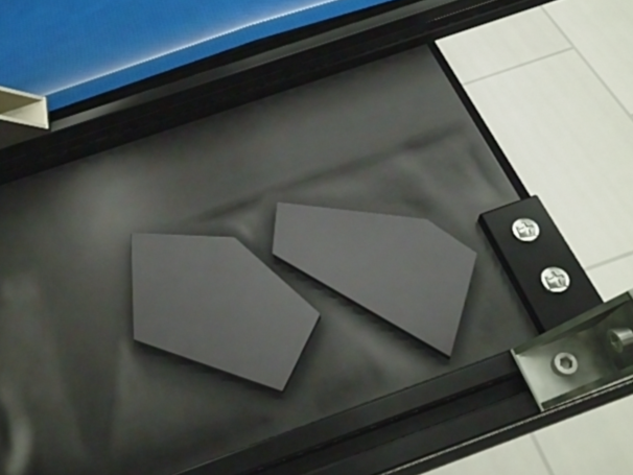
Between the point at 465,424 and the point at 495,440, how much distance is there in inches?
0.95

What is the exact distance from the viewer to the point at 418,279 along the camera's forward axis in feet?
0.599

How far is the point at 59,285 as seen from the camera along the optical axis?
0.204m

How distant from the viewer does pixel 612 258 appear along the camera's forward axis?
36.71 inches

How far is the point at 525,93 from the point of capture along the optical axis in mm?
1126

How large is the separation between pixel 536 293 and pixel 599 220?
3.042 feet

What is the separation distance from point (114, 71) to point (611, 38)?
128.3 centimetres

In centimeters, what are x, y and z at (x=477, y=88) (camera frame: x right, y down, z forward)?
(37.1, -34.3, 114.9)

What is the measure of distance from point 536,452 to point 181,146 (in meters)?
0.810

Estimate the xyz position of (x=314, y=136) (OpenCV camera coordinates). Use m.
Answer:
(-0.001, -0.045, 0.223)

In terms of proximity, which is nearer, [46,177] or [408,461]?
[408,461]

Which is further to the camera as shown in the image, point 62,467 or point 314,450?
point 62,467

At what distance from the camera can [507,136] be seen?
3.547 ft

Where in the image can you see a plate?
(244, 328)

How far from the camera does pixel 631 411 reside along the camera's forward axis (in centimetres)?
81.4

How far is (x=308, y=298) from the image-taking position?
189 millimetres

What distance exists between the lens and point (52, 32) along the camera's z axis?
27.3 cm

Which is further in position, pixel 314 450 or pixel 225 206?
pixel 225 206
